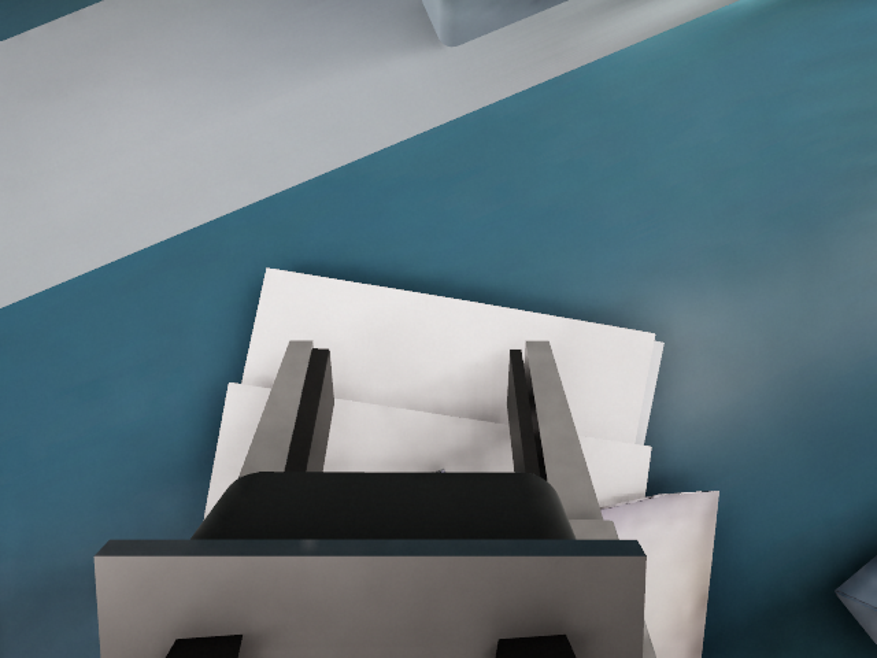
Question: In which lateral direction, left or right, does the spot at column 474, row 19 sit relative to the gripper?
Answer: Right

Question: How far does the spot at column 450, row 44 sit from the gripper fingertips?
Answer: 7.4 centimetres

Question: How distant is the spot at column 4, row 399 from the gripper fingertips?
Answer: 8.7 centimetres

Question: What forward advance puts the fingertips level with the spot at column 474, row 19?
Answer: 5.6 centimetres

